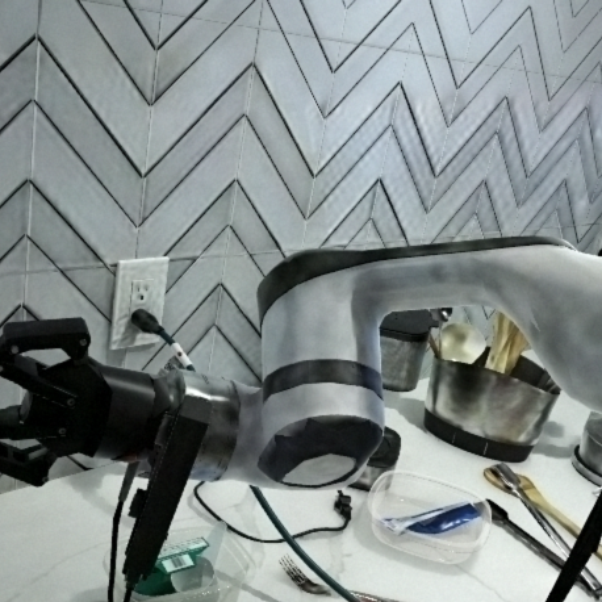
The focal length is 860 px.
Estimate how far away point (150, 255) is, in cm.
111.2
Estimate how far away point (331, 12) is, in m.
1.16
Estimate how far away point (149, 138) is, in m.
1.04
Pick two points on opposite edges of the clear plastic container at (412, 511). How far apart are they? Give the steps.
Physical span ≈ 17.1 cm
Edge pixels: (366, 496), (488, 537)
Span in pixels = √((488 − 366)² + (537 − 496)²) = 129 px
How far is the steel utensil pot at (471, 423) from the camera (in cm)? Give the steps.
Physical span ≈ 20.5 cm
Edge pixels: (428, 386), (547, 418)
Span in pixels = √((547 − 428)² + (418 − 386)²) = 123 px
Distance = focal length × physical span / span in pixels = 860 × 20.5 / 123 = 143.3 cm
